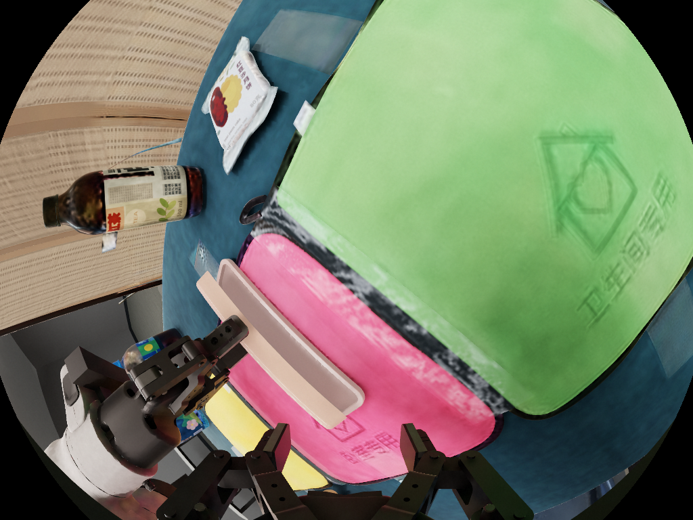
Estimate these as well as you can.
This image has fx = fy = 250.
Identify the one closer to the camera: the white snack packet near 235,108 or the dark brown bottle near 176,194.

the white snack packet

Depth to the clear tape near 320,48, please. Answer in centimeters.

15.2 centimeters

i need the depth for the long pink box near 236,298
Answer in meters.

0.258 meters

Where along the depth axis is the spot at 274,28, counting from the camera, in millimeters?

164 millimeters

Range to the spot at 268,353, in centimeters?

19.8 centimeters

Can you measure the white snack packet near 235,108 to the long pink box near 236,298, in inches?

7.7 inches

